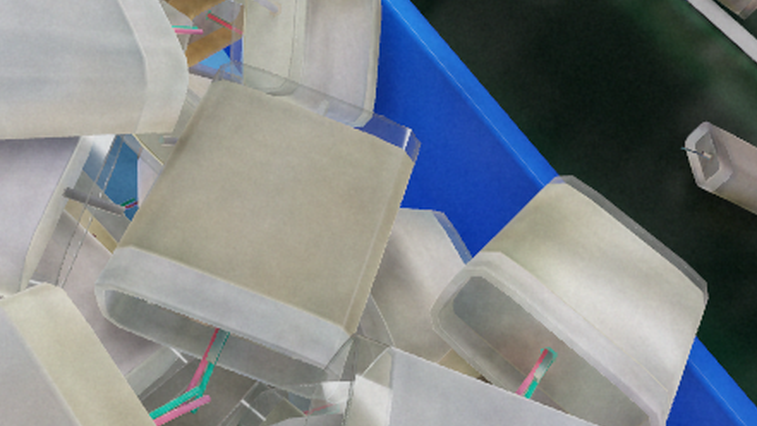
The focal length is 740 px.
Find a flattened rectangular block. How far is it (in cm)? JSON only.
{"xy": [735, 162], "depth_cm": 38.1}
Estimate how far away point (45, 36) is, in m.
0.111
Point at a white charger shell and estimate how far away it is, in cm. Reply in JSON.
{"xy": [527, 315], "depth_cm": 12.6}
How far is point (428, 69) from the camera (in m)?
0.209
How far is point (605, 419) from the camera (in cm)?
12.6
